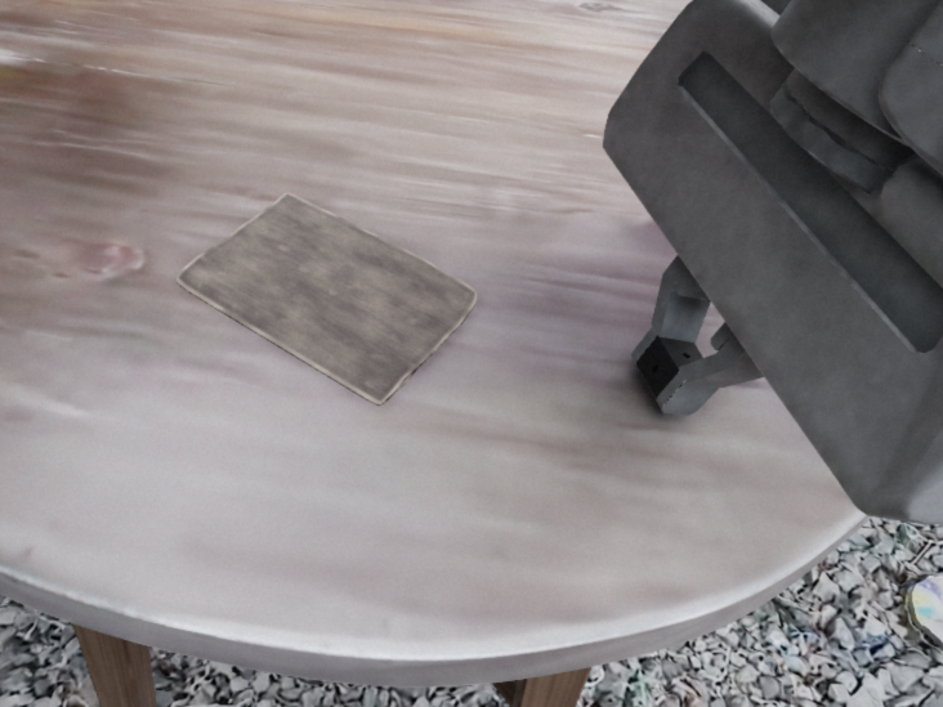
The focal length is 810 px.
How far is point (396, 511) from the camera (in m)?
0.281
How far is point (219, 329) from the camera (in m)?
0.331
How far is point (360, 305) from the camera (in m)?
0.340
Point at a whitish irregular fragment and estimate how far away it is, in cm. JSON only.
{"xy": [926, 599], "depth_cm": 84.8}
